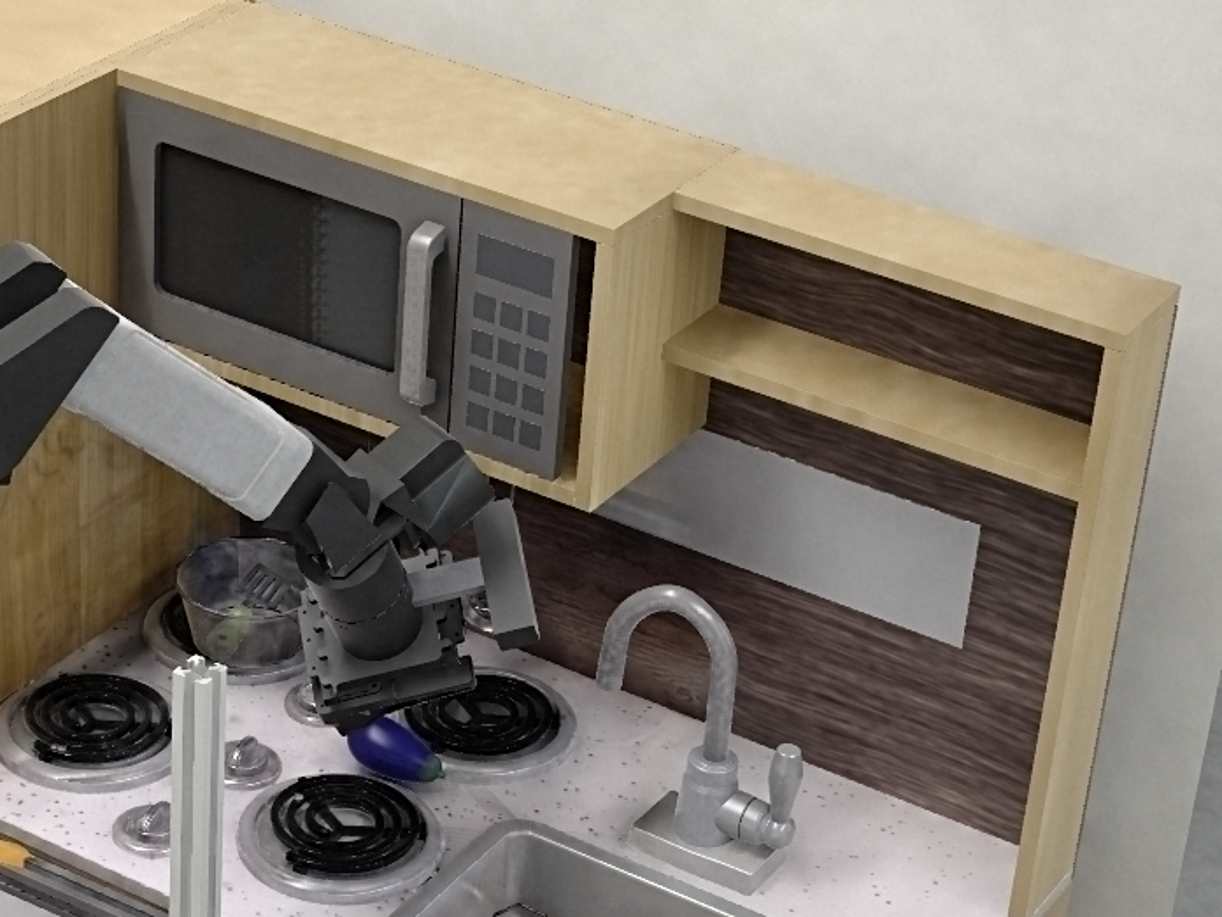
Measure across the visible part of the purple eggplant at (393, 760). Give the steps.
True span ≈ 3.5 cm
Edges: (383, 776), (412, 733)
Span in the image = √((412 - 383)² + (776 - 733)²) = 52 px
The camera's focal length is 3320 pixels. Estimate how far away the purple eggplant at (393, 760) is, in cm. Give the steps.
Depth = focal length · true span / span in the image = 3320 · 3.5 / 52 = 223.5 cm
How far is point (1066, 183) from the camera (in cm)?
210.2
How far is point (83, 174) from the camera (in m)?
2.155
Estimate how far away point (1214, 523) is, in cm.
214.4
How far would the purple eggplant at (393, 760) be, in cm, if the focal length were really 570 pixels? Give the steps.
Depth = focal length · true span / span in the image = 570 · 3.5 / 52 = 38.4 cm
